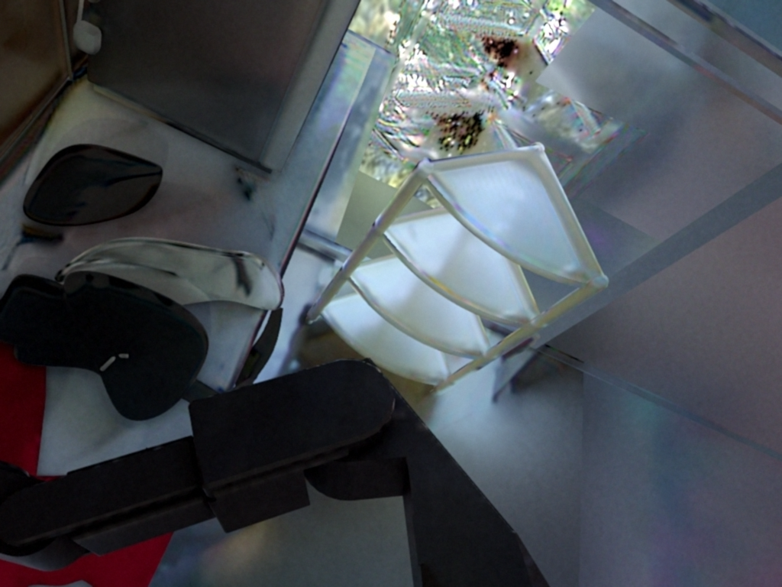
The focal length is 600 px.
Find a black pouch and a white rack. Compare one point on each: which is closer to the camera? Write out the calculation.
Black pouch: pixel (105, 189), depth ≈ 87.2 cm
White rack: pixel (547, 239), depth ≈ 134.3 cm
Comparison: 87.2 < 134.3
Closer: black pouch
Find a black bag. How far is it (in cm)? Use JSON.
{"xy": [160, 337], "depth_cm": 79.1}
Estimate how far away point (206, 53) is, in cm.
87.8
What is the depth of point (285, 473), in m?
0.474
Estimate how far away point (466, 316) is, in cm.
171.7
